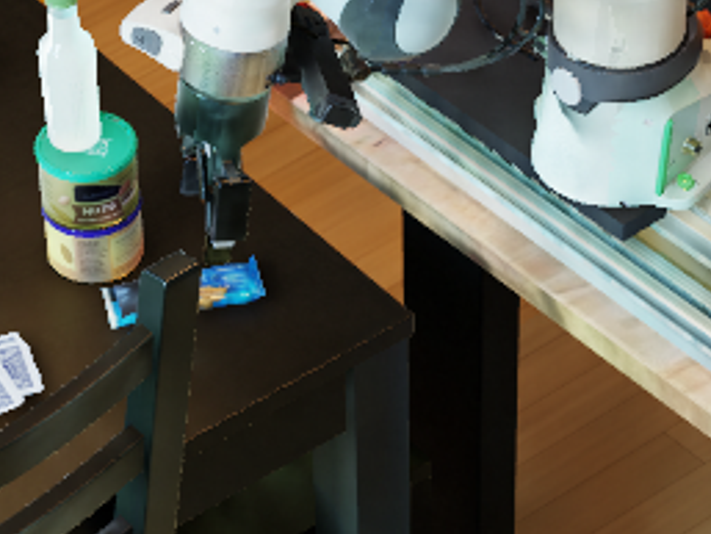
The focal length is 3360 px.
The photo places the spot at pixel (225, 302) at a depth of 2.88 metres.
Looking through the camera, the spot at pixel (37, 286) is about 2.90 metres away.
The photo places the spot at pixel (474, 280) at a depth of 3.03 metres.
The range from the camera to the spot at pixel (416, 192) is 3.02 metres.
The real-world distance between the spot at pixel (419, 175) and the spot at pixel (474, 280) is approximately 0.11 metres.
The photo places the spot at pixel (167, 532) at a depth of 2.74 metres.
